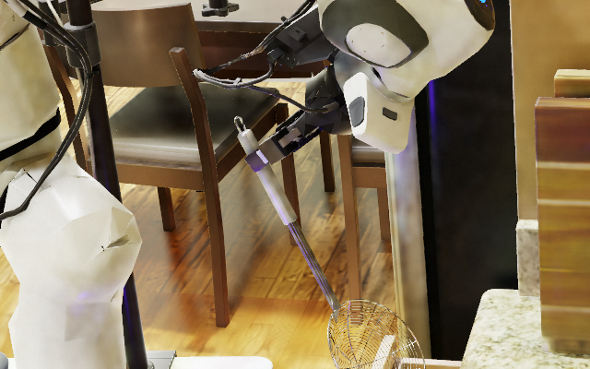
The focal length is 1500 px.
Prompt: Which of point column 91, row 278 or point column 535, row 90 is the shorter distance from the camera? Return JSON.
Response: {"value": "point column 91, row 278"}

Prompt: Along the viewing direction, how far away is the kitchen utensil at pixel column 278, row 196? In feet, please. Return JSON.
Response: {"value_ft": 5.7}

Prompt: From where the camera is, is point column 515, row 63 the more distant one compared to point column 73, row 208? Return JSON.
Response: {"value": true}

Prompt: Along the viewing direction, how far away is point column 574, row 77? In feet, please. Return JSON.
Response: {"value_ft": 5.6}

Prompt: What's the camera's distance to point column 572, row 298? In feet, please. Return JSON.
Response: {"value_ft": 5.8}

